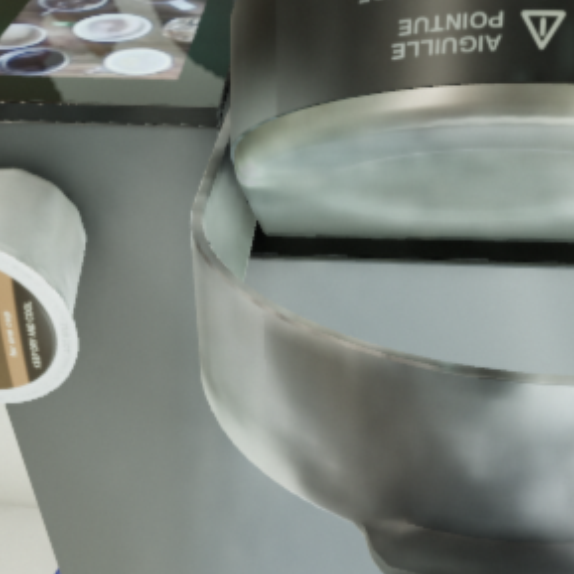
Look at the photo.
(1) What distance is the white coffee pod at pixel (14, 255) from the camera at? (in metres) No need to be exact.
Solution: 0.20
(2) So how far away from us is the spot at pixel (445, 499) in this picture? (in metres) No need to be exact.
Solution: 0.12
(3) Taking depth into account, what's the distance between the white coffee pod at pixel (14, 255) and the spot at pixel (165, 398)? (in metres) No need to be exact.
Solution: 0.10
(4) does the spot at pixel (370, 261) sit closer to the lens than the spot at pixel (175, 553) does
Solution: yes
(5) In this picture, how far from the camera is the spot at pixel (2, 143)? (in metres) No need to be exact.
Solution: 0.23
